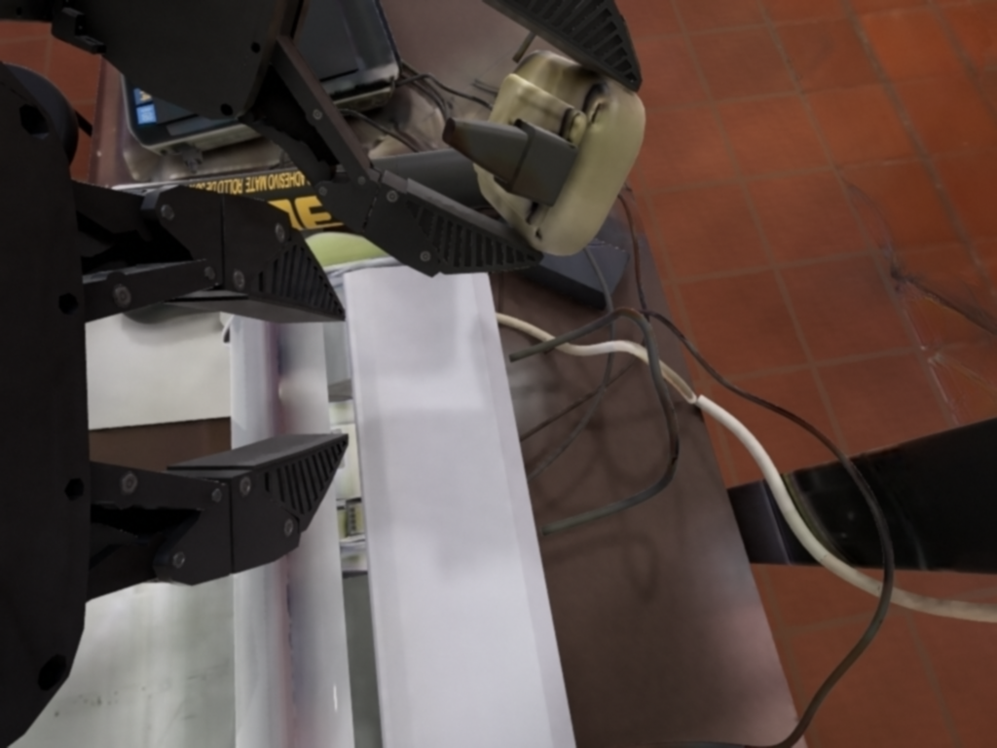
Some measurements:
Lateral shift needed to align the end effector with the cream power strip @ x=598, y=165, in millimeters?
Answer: Right 110 mm.
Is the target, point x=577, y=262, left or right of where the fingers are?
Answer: Right.
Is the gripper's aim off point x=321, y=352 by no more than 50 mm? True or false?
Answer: True.
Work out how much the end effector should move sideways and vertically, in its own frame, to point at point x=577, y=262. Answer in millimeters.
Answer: Right 117 mm, up 90 mm.
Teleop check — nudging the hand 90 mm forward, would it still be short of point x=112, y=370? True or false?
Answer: True.
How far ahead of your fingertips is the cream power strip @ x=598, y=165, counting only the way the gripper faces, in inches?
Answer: 0.3 in.
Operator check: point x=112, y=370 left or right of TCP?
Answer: Left.
